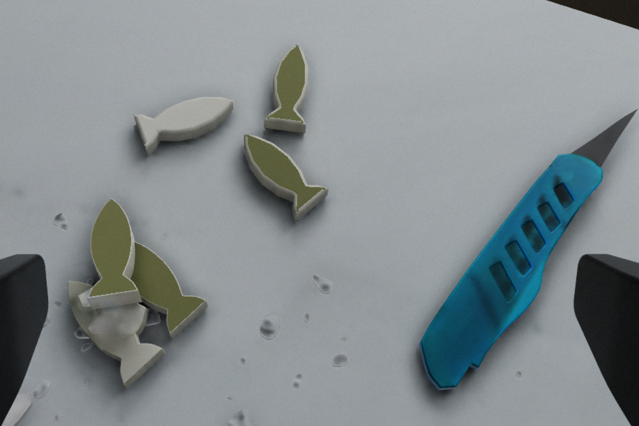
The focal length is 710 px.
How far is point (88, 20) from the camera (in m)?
0.44
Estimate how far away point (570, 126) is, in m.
0.42
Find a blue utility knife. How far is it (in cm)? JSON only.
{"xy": [469, 322], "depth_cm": 35.0}
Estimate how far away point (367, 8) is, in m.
0.45
